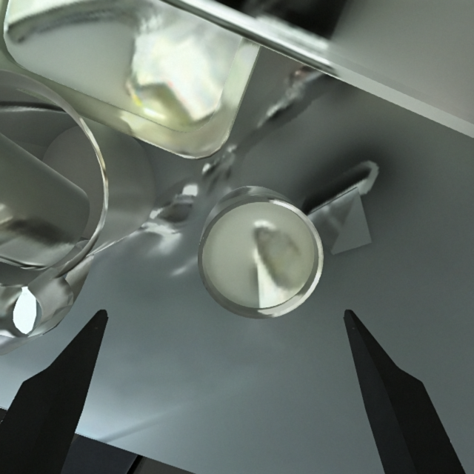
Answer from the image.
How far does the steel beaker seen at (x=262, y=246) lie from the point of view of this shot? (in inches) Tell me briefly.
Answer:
7.9 inches.
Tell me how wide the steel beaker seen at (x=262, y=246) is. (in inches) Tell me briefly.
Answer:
Roughly 3.6 inches.
